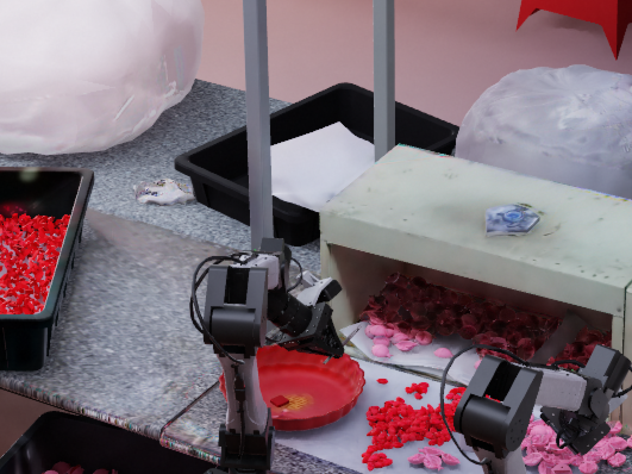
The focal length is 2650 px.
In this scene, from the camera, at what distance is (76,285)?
16.382ft

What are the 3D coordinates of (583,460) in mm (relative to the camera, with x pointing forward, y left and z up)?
(4427, -447, -373)

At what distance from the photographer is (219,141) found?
208.81 inches

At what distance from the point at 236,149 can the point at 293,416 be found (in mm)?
915

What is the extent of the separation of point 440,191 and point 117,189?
0.896 meters

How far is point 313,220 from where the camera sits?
16.692 feet

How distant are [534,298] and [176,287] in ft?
2.225

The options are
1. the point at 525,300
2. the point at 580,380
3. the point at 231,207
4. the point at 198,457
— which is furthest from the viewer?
the point at 231,207

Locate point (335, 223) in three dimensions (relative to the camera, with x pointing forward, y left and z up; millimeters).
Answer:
(4634, -33, 24)

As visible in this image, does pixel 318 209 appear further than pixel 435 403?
Yes

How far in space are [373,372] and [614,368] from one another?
0.675 metres

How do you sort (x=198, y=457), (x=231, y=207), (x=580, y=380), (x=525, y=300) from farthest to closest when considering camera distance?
1. (x=231, y=207)
2. (x=525, y=300)
3. (x=198, y=457)
4. (x=580, y=380)

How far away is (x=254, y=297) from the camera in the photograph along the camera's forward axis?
409.7 centimetres

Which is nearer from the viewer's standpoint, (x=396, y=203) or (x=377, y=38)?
(x=396, y=203)

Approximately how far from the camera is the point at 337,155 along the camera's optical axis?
5168mm

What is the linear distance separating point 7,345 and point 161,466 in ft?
1.176

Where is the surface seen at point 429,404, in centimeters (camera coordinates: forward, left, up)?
(454.5, -19.4, -28.7)

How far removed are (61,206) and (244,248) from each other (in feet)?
1.215

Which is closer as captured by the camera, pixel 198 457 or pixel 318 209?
pixel 198 457

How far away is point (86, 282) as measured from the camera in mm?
5001

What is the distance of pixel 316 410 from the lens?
4.583 m

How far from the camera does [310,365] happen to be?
15.399 feet

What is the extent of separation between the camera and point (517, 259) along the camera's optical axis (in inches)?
175.81
